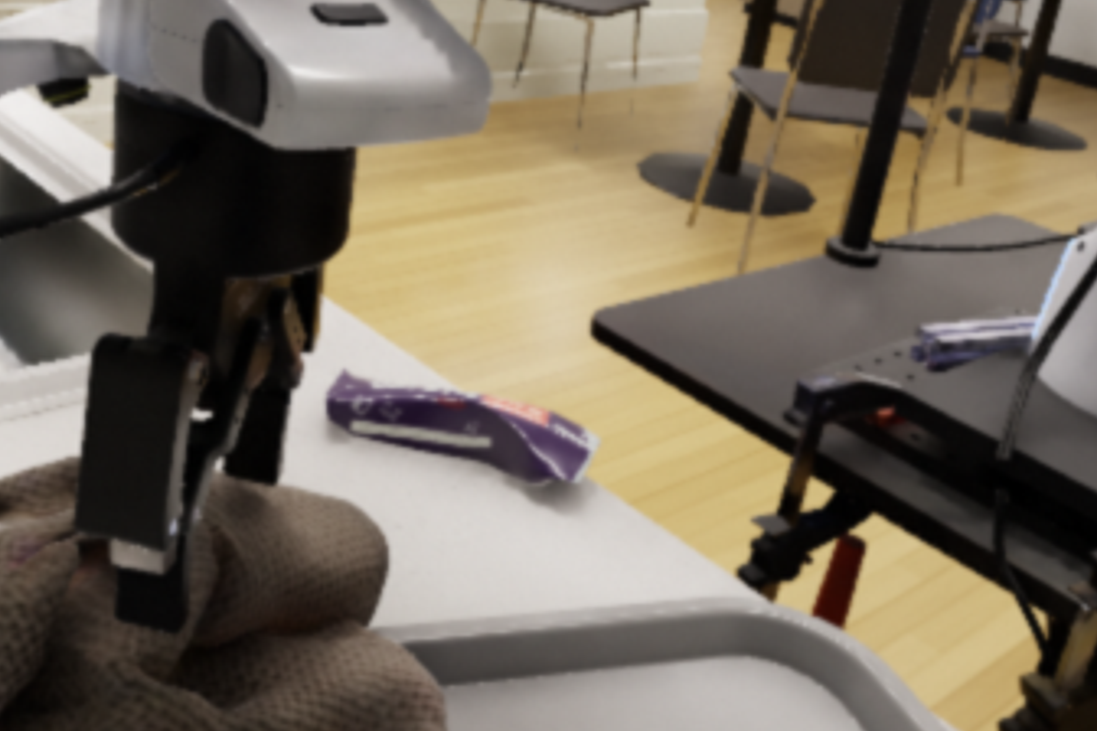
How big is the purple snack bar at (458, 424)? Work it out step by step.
Physical size ≈ 13.9 cm
Edge pixels: (329, 389), (590, 460)
Apparent size = √((590 − 329)² + (460 − 389)²) = 270 px
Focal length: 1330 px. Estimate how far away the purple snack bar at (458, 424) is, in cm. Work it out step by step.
Distance = focal length × physical size ÷ apparent size = 1330 × 13.9 ÷ 270 = 68.5 cm
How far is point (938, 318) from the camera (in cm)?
106.9
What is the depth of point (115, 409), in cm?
36.4
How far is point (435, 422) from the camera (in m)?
0.681
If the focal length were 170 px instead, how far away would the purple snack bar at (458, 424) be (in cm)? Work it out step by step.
Distance = focal length × physical size ÷ apparent size = 170 × 13.9 ÷ 270 = 8.8 cm
